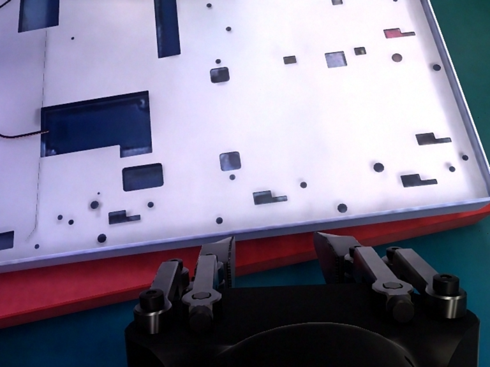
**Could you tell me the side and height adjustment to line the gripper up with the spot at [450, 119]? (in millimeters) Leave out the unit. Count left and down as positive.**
[-116, -61]

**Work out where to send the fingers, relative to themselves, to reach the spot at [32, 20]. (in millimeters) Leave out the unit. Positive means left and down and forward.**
[181, -137, 141]

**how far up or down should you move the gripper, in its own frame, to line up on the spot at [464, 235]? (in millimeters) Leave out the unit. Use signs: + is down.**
27

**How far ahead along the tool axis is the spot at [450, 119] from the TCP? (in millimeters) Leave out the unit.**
64

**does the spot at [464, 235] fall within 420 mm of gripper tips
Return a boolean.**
True

